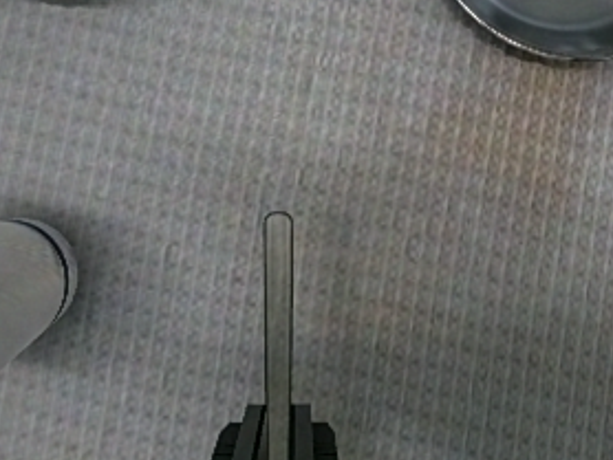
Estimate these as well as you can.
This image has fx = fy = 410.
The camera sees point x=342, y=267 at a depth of 20 centimetres.
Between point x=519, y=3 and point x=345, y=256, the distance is 14 centimetres.
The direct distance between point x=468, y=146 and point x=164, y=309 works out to 16 centimetres.
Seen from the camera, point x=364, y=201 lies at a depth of 19 centimetres.
